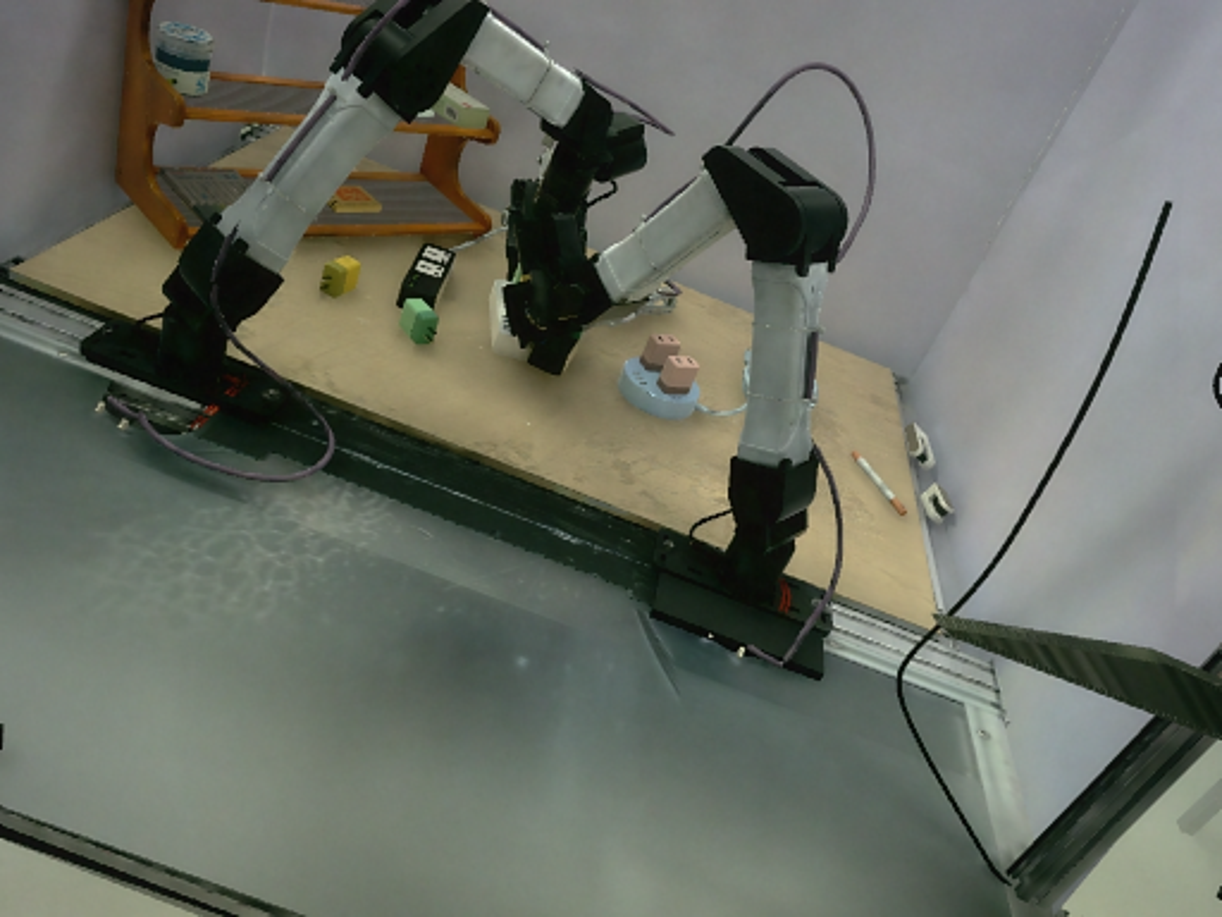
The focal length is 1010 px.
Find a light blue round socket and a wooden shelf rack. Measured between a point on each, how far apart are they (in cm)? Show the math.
Light blue round socket: at (631, 385), depth ≈ 132.4 cm
Wooden shelf rack: at (139, 170), depth ≈ 127.3 cm
Difference across the image ≈ 67.4 cm
Depth difference = 132.4 - 127.3 = 5.1 cm
Total distance = √(difference across the image² + depth difference²) = √(67.4² + 5.1²) = 67.6 cm
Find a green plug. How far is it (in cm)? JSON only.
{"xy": [418, 318], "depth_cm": 124.3}
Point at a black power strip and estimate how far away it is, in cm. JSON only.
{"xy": [426, 271], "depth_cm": 136.6}
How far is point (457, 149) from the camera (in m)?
1.578
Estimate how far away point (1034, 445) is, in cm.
123.1
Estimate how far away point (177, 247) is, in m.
1.241
